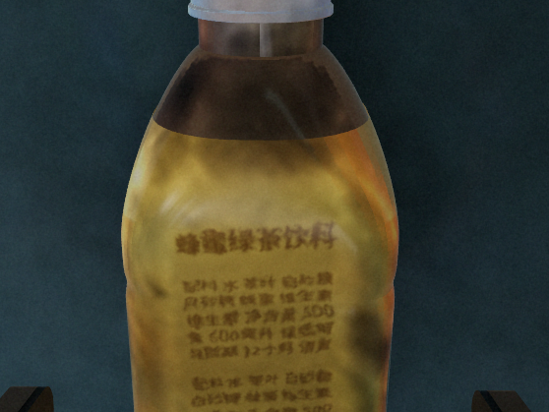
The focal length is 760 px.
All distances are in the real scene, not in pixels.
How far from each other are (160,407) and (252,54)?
7.8 centimetres

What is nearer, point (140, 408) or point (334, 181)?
point (334, 181)

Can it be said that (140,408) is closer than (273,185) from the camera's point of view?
No

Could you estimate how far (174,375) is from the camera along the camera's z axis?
0.162m

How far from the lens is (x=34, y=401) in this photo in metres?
0.132

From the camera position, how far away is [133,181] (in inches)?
6.20

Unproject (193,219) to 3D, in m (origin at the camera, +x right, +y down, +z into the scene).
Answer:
(-0.016, 0.003, 0.149)

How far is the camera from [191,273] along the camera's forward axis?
6.01 inches

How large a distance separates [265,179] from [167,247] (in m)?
0.024

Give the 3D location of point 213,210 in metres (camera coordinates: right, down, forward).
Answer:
(-0.012, 0.001, 0.149)

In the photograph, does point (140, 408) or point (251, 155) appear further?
point (140, 408)

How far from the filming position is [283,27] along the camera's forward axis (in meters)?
0.151

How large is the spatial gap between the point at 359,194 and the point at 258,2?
0.140 feet

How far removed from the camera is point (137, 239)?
0.153 m

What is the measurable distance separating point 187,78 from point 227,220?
3.2 cm

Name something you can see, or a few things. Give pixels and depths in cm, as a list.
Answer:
- yellow drink bottle [308, 210]: 14.9 cm

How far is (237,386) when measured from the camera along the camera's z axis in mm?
163

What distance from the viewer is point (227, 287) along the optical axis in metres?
0.154
